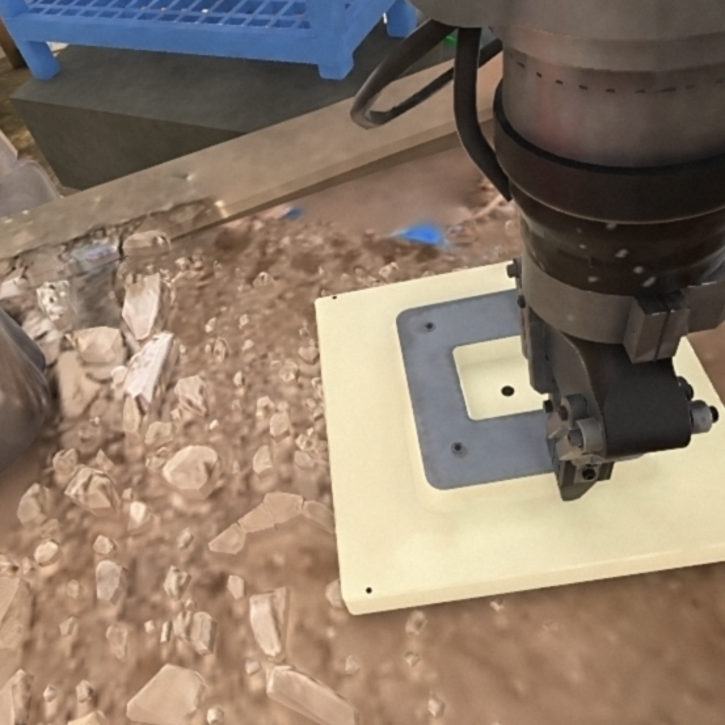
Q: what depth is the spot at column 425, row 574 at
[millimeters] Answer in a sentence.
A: The camera depth at the spot at column 425, row 574 is 300mm.
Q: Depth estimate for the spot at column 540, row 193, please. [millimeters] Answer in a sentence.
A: The camera is separated from the spot at column 540, row 193 by 157mm.
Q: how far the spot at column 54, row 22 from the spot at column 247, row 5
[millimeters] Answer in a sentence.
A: Taking depth into account, the spot at column 54, row 22 and the spot at column 247, row 5 are 207mm apart.
